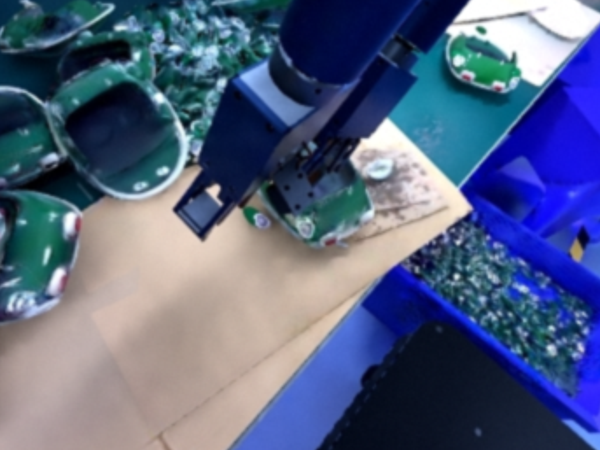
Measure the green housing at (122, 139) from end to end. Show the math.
Real size ~ 17.8 cm
Opposite edges: (82, 72), (155, 194)
Apparent size = sqrt((155 - 82)**2 + (194 - 72)**2) = 142 px
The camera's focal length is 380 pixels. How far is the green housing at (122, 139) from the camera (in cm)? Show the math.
Distance from the camera = focal length * real size / apparent size = 380 * 17.8 / 142 = 47.6 cm
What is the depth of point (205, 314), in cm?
41.4
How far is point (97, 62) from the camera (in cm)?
46.9
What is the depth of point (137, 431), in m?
0.346
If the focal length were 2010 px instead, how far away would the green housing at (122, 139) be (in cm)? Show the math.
Distance from the camera = focal length * real size / apparent size = 2010 * 17.8 / 142 = 252.0 cm
